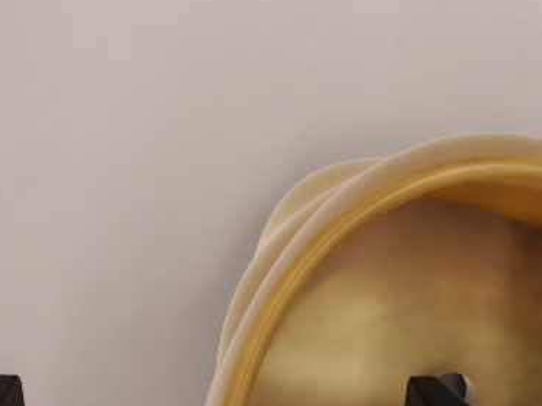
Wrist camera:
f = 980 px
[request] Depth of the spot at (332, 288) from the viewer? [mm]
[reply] 161 mm
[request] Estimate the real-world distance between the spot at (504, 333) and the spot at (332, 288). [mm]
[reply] 29 mm
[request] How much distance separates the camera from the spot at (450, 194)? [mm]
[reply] 158 mm
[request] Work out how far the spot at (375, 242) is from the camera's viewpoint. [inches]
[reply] 6.4 in
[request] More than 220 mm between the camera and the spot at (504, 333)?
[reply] no
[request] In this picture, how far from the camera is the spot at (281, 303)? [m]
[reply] 0.089 m
